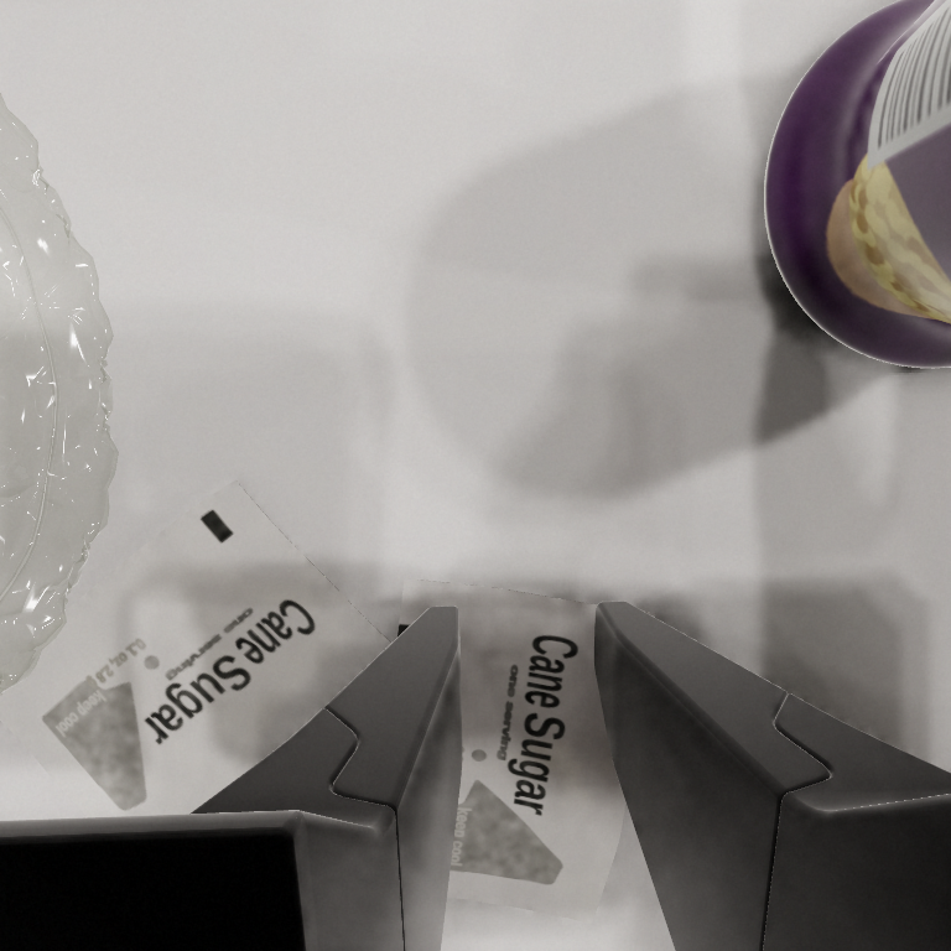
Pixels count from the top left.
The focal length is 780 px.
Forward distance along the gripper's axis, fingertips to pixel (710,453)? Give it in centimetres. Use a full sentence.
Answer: Pixel (710,453) lies ahead of the gripper tips, along the gripper axis, by 1.3 cm.
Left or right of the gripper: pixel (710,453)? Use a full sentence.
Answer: Relative to the end effector, pixel (710,453) falls on the right.
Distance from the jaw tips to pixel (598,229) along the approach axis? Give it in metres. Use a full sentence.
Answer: For the fingertips to be even with pixel (598,229), the arm must advance 0.019 m.
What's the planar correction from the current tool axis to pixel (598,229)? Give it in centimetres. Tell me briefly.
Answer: Move the gripper 1.1 cm right and 5.5 cm up.
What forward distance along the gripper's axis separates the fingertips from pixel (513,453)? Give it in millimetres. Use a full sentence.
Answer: Ignoring sideways offset, pixel (513,453) is ahead of the fingertips along the tool axis by 14 mm.
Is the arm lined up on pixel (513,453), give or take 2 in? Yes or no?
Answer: Yes.
